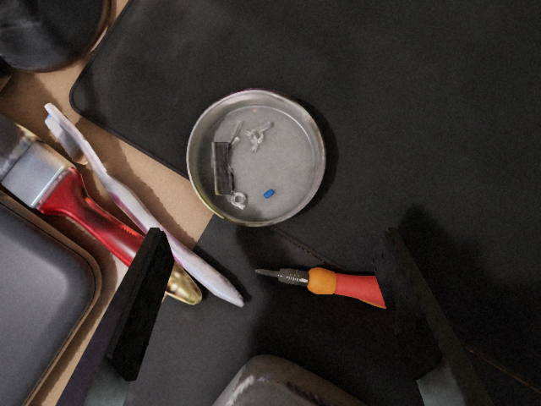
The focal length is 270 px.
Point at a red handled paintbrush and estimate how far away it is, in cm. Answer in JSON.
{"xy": [19, 163], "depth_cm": 17.7}
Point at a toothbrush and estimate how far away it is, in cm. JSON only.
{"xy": [129, 199], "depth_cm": 17.2}
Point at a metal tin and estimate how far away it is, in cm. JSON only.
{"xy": [296, 142], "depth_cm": 18.8}
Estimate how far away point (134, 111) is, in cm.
19.1
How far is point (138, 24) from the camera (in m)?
0.20
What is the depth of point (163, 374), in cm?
17.8
